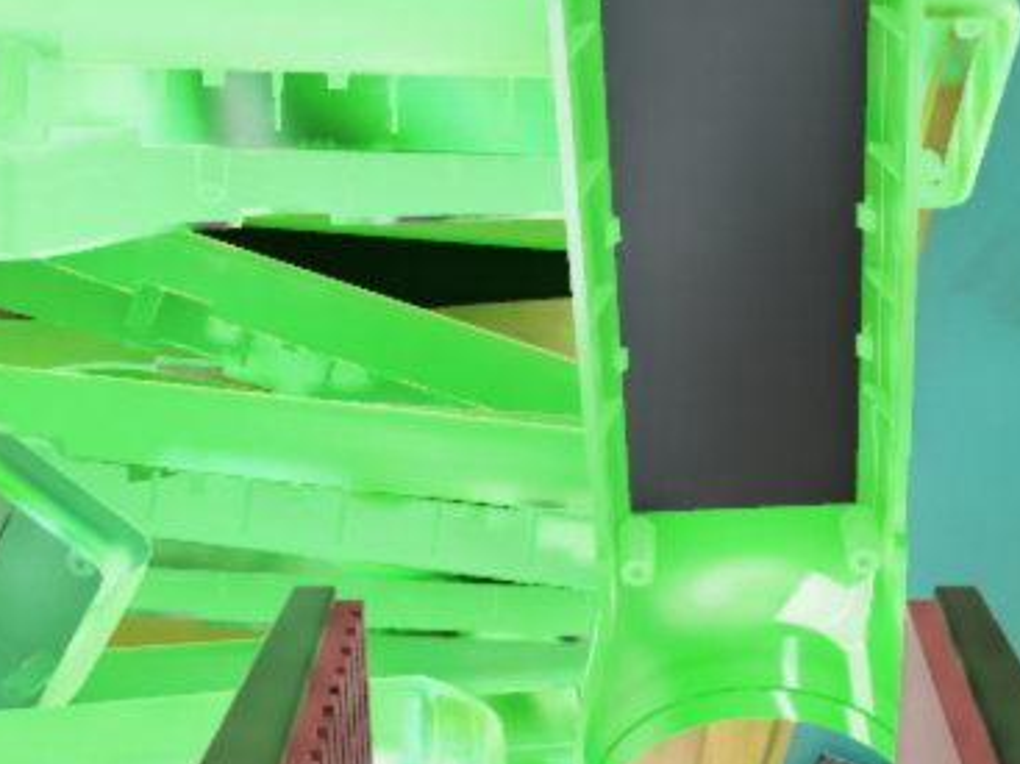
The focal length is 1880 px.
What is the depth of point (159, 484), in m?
0.34
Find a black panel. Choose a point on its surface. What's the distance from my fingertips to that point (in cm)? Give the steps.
Where the fingertips would meet: at (633, 681), depth ~ 19.8 cm
Black panel: at (762, 251), depth ~ 23.5 cm
Ahead = object depth - fingertip depth = 23.5 - 19.8 = 3.7 cm
Right of the fingertips ~ 1.7 cm
Down from the fingertips ~ -5.1 cm
Distance = sqrt(ahead**2 + right**2 + down**2) = sqrt(3.7**2 + 1.7**2 + (-5.1)**2) = 6.5 cm
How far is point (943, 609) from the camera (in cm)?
18.8
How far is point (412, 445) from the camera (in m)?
0.29
